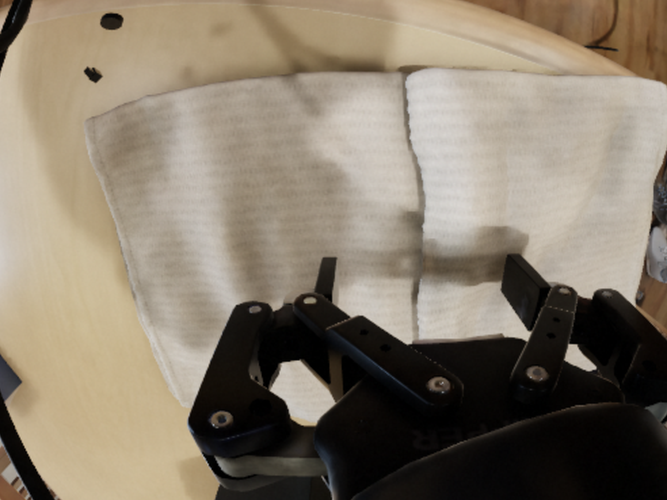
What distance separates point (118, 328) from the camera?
21.8 centimetres

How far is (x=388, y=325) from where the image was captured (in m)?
0.19

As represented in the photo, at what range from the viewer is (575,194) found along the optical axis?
0.467ft

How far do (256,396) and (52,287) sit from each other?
9.68 inches

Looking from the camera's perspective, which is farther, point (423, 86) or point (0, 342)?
point (0, 342)

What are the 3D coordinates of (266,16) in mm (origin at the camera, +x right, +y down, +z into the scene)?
(-35, -110, 136)

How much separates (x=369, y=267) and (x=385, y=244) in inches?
0.60

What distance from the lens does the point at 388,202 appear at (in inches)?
6.35

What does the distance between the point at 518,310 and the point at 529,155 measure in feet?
0.24

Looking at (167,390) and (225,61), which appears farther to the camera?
(167,390)

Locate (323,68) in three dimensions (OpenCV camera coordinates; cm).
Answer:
(-0.6, -8.4, 14.5)

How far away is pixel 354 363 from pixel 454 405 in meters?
0.04

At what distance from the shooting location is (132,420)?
0.27 m

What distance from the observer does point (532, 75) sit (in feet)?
0.40

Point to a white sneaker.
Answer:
(658, 243)

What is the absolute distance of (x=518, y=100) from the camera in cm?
12.7

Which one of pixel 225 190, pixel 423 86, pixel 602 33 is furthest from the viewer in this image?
pixel 602 33

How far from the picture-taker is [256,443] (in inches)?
2.78
